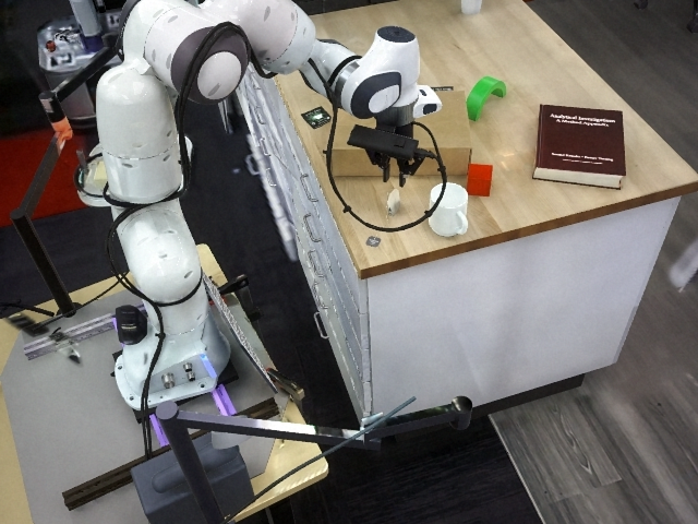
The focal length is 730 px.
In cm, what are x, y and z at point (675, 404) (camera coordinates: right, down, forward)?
(100.7, 43.9, 224.2)

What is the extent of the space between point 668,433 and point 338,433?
1583 mm

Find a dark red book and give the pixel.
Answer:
[577,131]

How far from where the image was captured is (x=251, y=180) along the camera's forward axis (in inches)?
119.97

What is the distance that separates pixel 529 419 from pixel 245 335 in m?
1.103

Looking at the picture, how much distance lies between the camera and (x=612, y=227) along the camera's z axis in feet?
5.620

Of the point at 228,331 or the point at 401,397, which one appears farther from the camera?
the point at 401,397

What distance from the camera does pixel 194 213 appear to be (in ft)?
9.605

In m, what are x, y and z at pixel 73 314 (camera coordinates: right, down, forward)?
(-0.593, 0.114, 1.566)

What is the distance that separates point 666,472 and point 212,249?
172.6 cm

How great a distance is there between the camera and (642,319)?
246.7 centimetres

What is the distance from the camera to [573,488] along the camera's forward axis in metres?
2.075

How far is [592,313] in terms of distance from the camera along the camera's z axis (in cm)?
196.5

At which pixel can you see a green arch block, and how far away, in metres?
[490,85], 1.805 metres

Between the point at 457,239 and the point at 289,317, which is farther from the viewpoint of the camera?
the point at 289,317

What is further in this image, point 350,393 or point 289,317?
point 289,317

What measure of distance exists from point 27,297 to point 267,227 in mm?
918

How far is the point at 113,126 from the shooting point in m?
0.992

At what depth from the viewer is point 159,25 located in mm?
966
